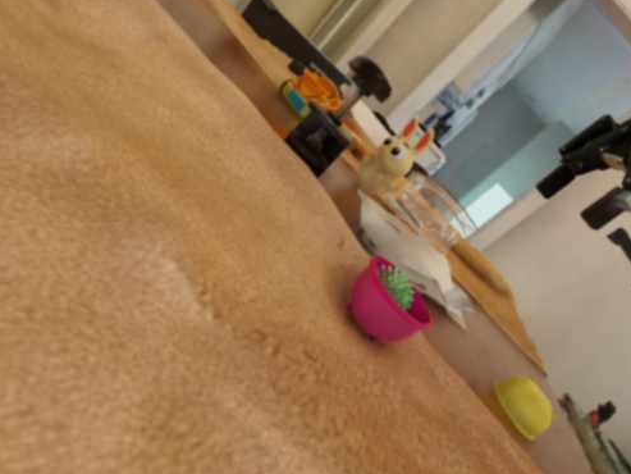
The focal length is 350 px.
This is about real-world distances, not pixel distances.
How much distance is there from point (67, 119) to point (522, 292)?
234.4 cm

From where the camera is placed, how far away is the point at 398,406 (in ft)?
0.638

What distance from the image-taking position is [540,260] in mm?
1954

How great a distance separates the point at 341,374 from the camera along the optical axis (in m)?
0.176

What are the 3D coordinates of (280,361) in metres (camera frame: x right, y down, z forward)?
(-0.014, 0.054, 0.153)

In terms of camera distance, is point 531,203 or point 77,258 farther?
point 531,203

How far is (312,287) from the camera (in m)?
0.211

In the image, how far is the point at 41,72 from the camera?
0.179m

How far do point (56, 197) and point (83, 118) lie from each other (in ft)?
0.167

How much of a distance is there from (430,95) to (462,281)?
5.688ft

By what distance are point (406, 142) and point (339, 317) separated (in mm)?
354

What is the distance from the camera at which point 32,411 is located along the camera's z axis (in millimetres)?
92

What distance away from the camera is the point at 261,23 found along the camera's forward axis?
797 mm

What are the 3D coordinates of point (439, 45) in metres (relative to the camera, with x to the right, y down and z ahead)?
(0.718, -1.096, 1.957)

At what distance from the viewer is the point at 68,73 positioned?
194 mm

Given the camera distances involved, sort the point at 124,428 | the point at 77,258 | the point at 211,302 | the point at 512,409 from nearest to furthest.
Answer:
the point at 124,428 → the point at 77,258 → the point at 211,302 → the point at 512,409
